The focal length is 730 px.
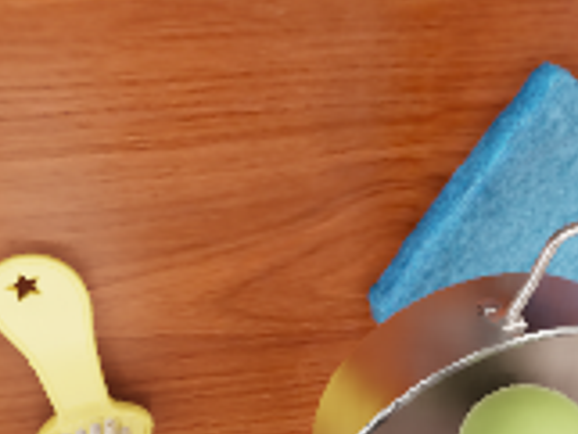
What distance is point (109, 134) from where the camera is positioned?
0.220m

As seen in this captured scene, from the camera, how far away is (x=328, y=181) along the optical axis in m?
0.242

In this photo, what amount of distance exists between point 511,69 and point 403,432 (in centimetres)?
12.1

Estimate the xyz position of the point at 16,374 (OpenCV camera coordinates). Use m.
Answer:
(-0.092, 0.054, 0.257)

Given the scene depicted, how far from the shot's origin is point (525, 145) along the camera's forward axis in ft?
0.773

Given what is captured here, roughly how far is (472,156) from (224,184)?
3.28 inches

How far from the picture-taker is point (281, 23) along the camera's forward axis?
0.698ft

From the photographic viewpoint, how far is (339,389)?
16.6 centimetres

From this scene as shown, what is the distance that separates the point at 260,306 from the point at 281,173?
0.174ft

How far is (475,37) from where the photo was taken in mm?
226

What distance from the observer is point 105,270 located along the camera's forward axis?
243 mm

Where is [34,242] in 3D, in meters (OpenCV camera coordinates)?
(-0.077, 0.008, 0.233)

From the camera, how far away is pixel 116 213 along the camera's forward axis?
23.3cm

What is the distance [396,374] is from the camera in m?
0.151

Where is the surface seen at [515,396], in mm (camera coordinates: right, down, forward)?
(54, 43, 168)
